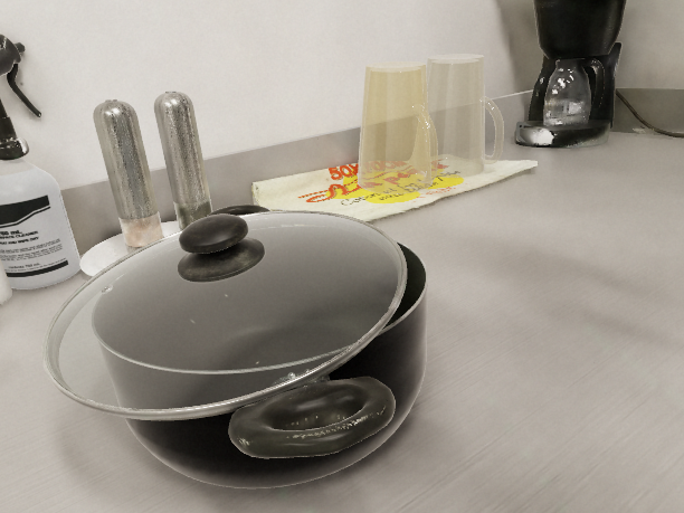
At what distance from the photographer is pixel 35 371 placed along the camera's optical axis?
0.49 m

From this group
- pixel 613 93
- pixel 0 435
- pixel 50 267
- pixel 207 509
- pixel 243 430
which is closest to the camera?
pixel 243 430

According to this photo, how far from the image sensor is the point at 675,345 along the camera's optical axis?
455mm

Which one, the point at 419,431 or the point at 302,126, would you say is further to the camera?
the point at 302,126

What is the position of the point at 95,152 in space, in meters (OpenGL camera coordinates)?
(-0.365, 0.153, -0.778)

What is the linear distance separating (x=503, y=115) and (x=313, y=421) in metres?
1.22

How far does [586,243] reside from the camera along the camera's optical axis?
67.9cm

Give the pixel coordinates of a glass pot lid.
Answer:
(208, 303)

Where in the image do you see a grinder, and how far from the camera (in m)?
(178, 151), 0.692 m

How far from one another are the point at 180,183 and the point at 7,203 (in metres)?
0.21

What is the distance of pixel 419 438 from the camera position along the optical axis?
1.214 feet

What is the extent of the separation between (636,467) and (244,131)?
76.8 cm

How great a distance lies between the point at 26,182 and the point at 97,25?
10.17 inches

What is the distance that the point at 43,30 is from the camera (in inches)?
27.66

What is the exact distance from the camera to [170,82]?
822 millimetres

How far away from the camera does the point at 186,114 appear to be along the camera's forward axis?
68.4 cm

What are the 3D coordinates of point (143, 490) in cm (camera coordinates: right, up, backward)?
(-13.2, -15.5, -34.1)

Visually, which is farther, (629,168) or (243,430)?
(629,168)

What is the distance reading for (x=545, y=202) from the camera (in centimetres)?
84.3

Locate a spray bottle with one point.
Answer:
(21,214)
